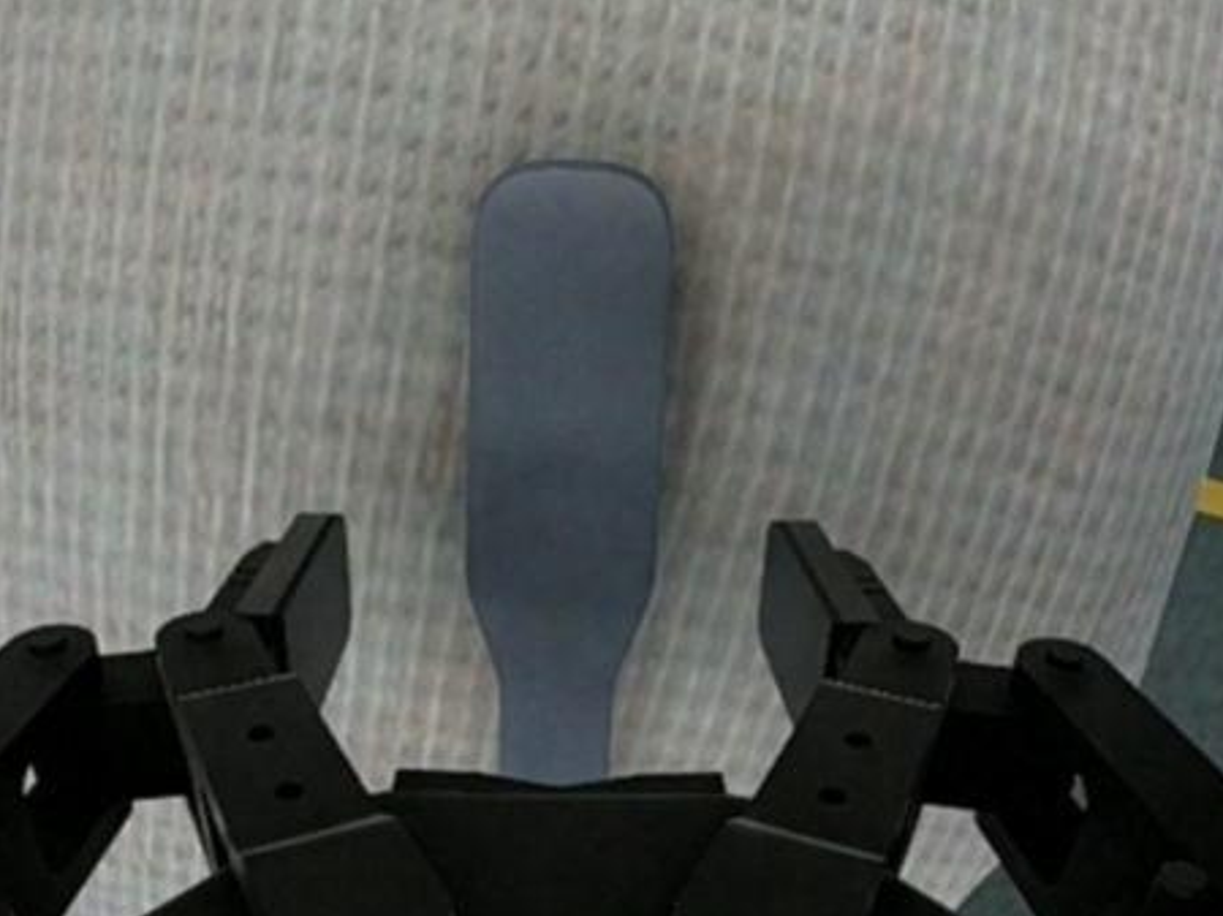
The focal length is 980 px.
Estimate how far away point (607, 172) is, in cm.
17.7
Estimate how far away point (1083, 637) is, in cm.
24.3
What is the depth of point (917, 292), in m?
0.215
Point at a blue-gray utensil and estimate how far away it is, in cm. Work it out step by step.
Position in the image: (531, 297)
Opposite edges: (467, 470), (659, 474)
Size in pixels = sqrt((659 - 467)^2 + (474 - 470)^2) = 192 px
Physical size ≈ 3.8 cm
Depth = focal length * physical size / size in pixels = 980 * 3.8 / 192 = 19.4 cm
